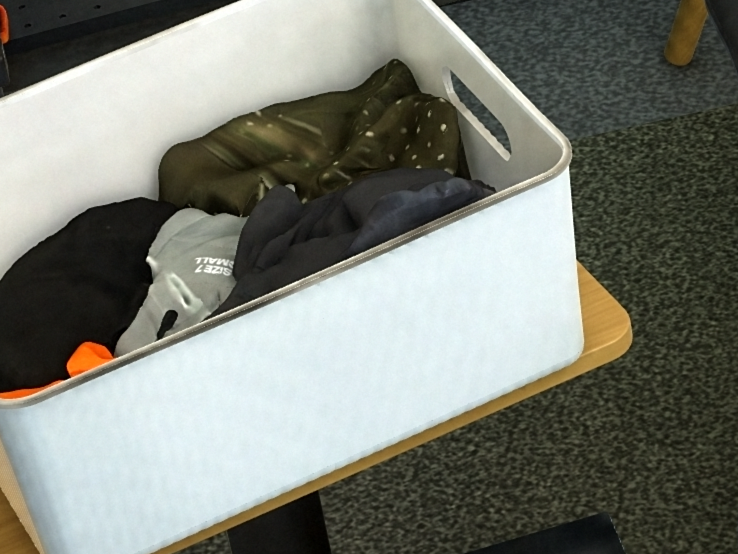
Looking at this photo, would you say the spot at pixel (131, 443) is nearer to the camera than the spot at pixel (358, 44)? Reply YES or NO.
YES

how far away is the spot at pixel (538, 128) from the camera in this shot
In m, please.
1.88 meters

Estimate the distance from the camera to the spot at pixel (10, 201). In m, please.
2.02 meters

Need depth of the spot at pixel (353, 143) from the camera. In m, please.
2.02 meters

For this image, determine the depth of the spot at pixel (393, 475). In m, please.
2.90 meters

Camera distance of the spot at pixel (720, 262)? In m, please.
3.08 meters

